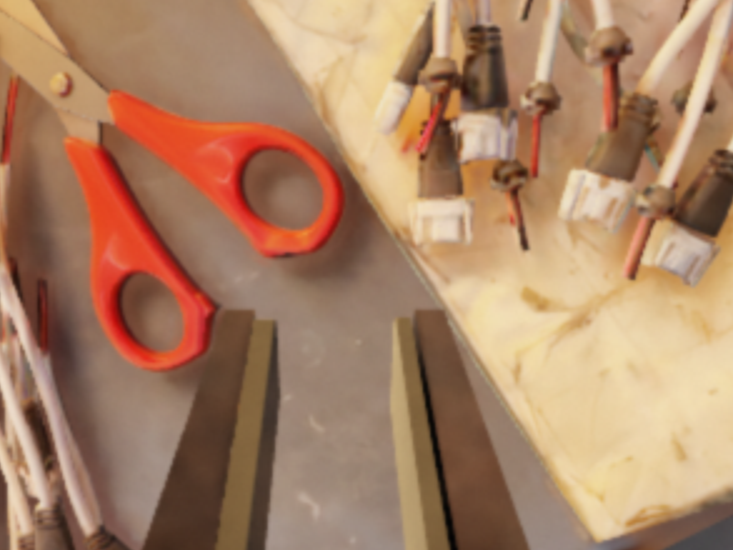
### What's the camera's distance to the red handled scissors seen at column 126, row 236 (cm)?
about 20.7 cm

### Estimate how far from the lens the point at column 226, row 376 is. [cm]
about 8.4 cm

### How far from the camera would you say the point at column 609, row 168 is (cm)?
about 17.1 cm

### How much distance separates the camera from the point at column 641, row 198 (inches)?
about 6.8 in

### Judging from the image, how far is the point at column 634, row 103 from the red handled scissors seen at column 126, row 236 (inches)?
about 5.6 in

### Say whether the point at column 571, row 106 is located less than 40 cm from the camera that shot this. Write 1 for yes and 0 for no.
1

